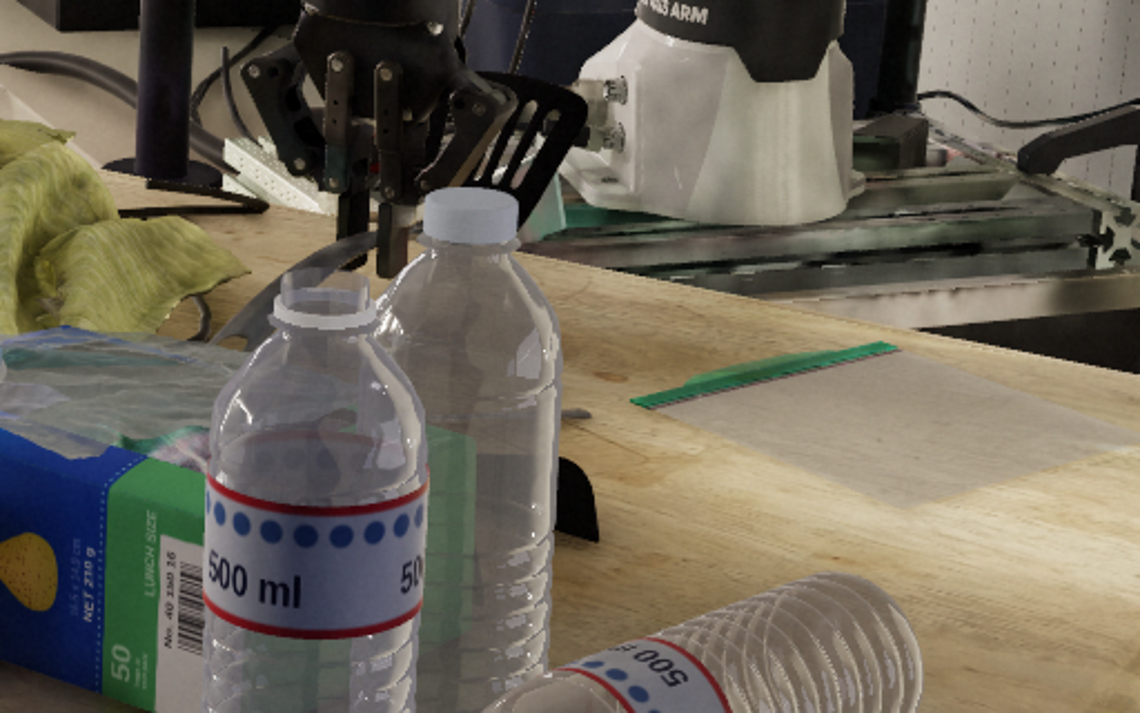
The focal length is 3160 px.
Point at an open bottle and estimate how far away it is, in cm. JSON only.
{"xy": [355, 495], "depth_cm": 87.4}
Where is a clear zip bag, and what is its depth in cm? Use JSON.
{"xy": [809, 406], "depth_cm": 142.2}
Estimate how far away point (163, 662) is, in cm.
105.7
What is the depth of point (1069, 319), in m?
1.952
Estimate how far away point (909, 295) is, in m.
1.892
